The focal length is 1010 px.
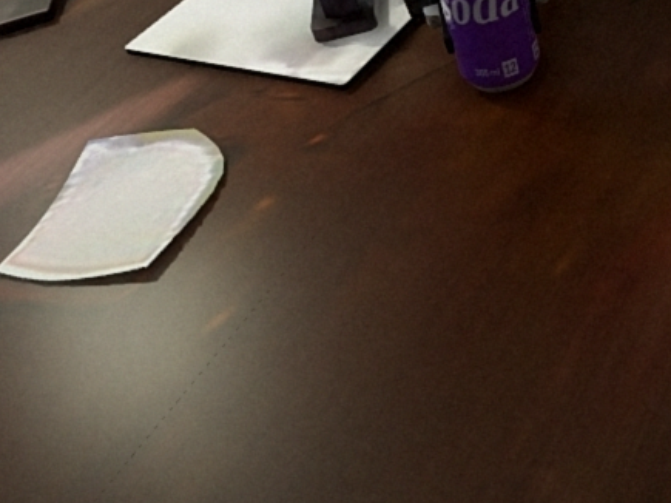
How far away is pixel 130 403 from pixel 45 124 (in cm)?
41.4

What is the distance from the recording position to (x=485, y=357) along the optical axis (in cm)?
58.9

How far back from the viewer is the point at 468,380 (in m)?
0.580

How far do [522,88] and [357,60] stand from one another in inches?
6.44

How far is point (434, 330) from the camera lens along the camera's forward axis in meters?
0.618

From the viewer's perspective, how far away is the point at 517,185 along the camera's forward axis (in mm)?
693

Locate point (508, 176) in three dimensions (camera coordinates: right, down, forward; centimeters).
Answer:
(12.1, -5.2, 70.3)

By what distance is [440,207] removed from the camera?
702 mm

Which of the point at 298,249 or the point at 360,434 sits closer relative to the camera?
the point at 360,434

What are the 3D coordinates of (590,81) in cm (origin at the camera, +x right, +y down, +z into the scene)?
(19.5, -13.0, 75.7)

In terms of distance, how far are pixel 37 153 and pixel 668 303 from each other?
60.1cm

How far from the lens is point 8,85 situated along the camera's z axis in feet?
3.512

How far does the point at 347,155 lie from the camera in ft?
2.575

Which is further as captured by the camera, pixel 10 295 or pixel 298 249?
pixel 10 295

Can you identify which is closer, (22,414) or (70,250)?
(22,414)

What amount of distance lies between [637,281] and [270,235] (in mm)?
272

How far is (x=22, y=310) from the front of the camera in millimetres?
768
